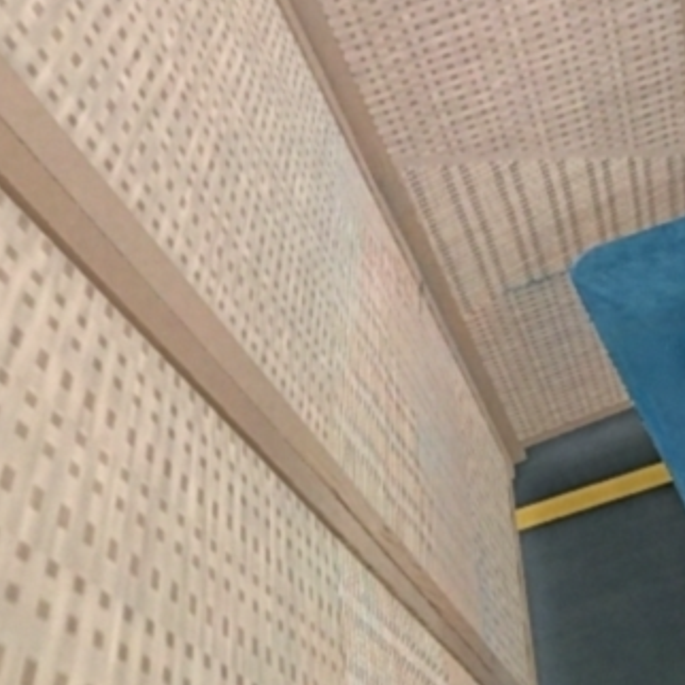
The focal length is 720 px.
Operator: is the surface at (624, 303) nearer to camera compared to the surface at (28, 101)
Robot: Nope.
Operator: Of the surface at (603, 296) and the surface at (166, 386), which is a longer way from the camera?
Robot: The surface at (603, 296).
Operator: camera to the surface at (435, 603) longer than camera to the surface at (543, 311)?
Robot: Nope.
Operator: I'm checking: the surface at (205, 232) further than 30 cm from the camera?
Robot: Yep.
